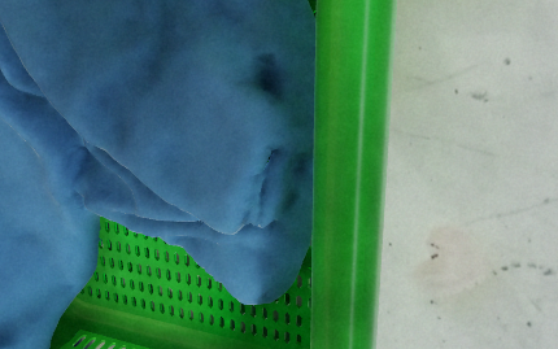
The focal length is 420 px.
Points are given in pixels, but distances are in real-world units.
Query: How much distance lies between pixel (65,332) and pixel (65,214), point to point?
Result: about 9.7 centimetres
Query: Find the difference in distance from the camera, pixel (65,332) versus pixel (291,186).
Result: about 12.9 centimetres
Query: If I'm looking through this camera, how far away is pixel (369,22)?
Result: about 8.3 centimetres
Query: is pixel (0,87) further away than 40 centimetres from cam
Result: no
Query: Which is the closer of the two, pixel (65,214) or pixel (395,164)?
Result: pixel (395,164)
